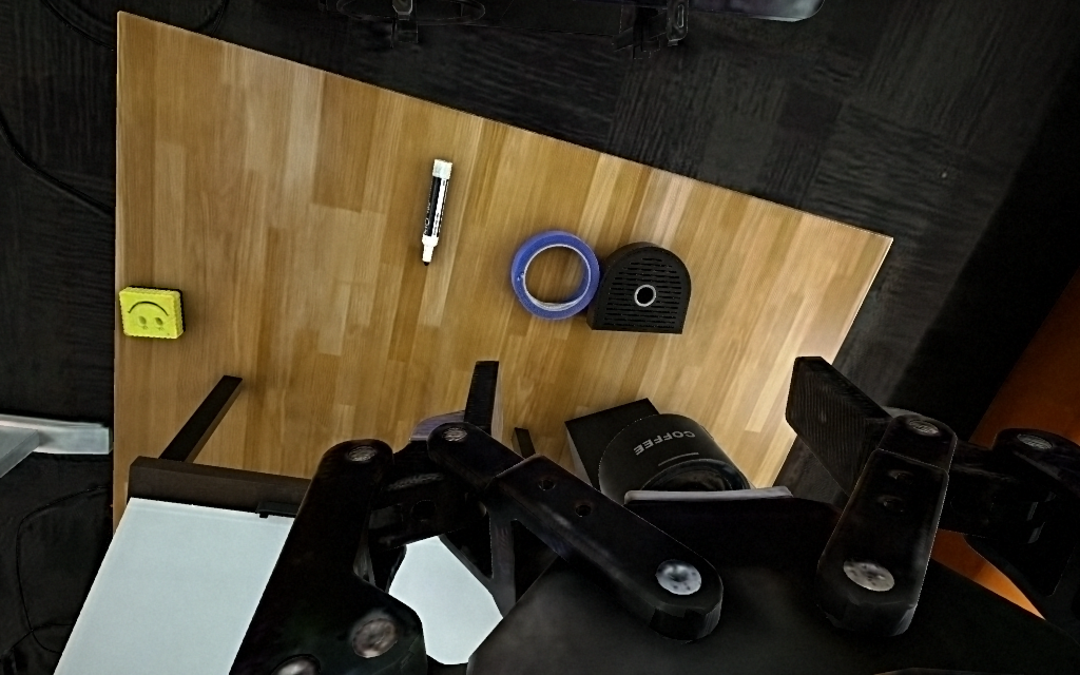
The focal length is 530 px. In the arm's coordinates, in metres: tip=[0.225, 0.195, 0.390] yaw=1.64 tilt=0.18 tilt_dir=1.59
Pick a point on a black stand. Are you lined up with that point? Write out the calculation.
Black stand: pixel (199, 482)
Spot straight below the gripper: (491, 190)
Offset right in the image ~ -0.281 m
Offset up in the image ~ -0.206 m
Image right, in the arm's axes = (cos(yaw), sin(yaw)) = (cos(1.64), sin(1.64)) = (-0.069, 0.998)
Image up, in the arm's axes = (-sin(yaw), cos(yaw)) = (-0.998, -0.069)
Move = offset right * image right + offset up * image up = -0.281 * (-0.069, 0.998) + (-0.206) * (-0.998, -0.069) = (0.225, -0.266) m
Goal = tip + move = (0.225, 0.195) + (0.225, -0.266) = (0.450, -0.071) m
Distance to move = sqrt(0.225**2 + (-0.266)**2) = 0.348 m
Lined up (within 0.02 m)? 0.348 >= 0.02, so no
